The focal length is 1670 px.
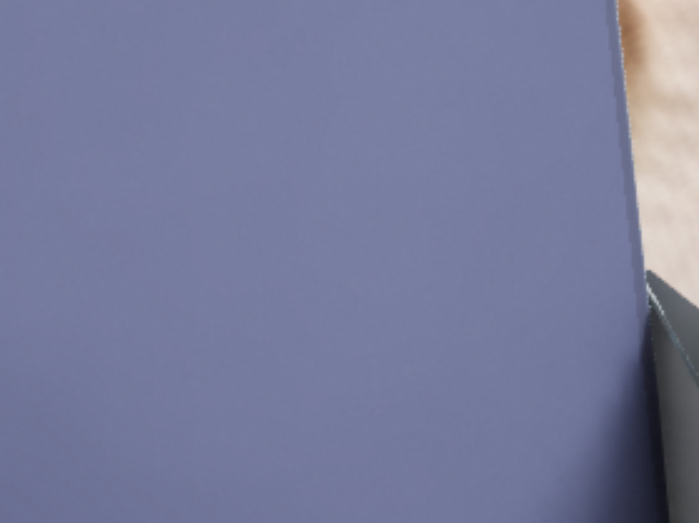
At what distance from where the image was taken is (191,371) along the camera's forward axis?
0.15m

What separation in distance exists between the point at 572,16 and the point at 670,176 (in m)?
0.20

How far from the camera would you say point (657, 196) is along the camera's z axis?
36.1 cm

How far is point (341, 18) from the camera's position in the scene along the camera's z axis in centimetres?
16.3

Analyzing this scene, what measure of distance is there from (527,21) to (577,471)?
45 mm

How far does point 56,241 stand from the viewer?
153mm

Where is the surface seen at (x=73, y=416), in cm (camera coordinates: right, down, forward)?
(-2.4, 1.4, 14.6)

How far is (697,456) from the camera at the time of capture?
0.13m

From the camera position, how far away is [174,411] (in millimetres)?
147

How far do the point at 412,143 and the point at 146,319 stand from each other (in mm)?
30

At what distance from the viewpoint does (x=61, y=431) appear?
0.478 feet

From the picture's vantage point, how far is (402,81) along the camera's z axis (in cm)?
16.0

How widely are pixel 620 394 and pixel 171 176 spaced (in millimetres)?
46

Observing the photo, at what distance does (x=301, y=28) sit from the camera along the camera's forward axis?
16.2cm

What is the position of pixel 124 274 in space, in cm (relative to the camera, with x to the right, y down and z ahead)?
(-2.1, 0.1, 15.2)

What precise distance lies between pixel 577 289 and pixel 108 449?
0.04 m

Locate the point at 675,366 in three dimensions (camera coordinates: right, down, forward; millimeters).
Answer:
(27, 9, 142)
